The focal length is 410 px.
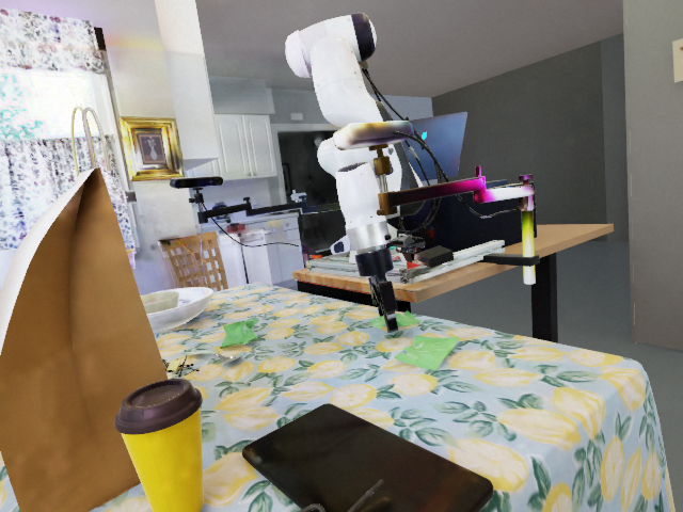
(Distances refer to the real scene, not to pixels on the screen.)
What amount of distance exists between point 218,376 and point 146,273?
4.836 ft

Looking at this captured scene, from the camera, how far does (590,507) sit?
50.6 cm

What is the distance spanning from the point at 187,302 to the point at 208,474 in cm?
92.8

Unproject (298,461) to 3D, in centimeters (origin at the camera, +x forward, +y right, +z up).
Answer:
(47.9, -5.0, -23.9)

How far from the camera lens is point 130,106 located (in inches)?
78.19

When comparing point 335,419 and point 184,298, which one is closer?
point 335,419

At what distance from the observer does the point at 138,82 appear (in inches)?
78.82

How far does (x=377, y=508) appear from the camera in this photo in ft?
1.29

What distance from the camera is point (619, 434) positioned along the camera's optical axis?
56.1 centimetres

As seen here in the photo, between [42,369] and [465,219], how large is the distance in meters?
1.15

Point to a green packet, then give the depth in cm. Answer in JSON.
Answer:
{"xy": [426, 354], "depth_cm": 72.1}

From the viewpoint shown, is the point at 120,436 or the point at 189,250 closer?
the point at 120,436

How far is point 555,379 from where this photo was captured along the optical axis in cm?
61.5

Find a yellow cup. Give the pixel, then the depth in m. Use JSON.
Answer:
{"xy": [173, 478], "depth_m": 0.405}

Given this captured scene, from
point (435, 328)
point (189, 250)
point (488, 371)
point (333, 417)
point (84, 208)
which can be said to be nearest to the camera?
point (84, 208)

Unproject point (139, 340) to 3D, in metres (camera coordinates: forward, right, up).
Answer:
(0.494, -0.243, -0.102)

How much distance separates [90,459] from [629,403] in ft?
2.31

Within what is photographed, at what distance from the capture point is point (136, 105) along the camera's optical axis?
2.00m

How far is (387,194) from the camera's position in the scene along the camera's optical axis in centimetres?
67.2

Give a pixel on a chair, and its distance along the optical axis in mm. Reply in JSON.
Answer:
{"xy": [193, 248], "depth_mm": 2139}
